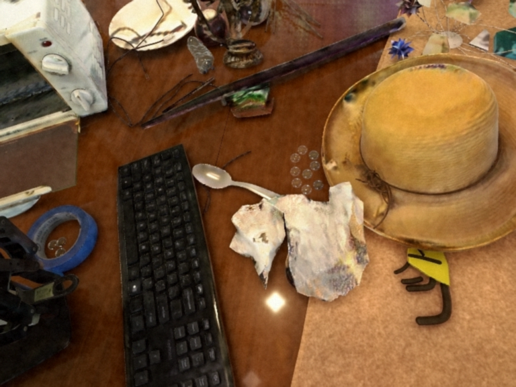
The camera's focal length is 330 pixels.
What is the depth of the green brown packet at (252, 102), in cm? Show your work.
Actual size: about 7.5 cm
Opposite edges: (231, 110), (268, 97)
Size in the image = sqrt((268 - 231)^2 + (110 - 97)^2) = 39 px
Depth = focal length * actual size / size in the image = 330 * 7.5 / 39 = 63.5 cm
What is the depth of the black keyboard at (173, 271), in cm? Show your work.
Actual size: about 14.0 cm
Opposite edges: (121, 282), (211, 264)
Size in the image = sqrt((211 - 121)^2 + (282 - 264)^2) = 92 px
Depth = focal length * actual size / size in the image = 330 * 14.0 / 92 = 50.2 cm
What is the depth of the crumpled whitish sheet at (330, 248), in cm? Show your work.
Actual size: about 14.0 cm
Opposite edges: (314, 201), (346, 293)
Size in the image = sqrt((346 - 314)^2 + (293 - 201)^2) = 97 px
Depth = focal length * actual size / size in the image = 330 * 14.0 / 97 = 47.6 cm
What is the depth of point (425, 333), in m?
0.408
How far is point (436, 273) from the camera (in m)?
0.427
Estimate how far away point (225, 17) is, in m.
0.776
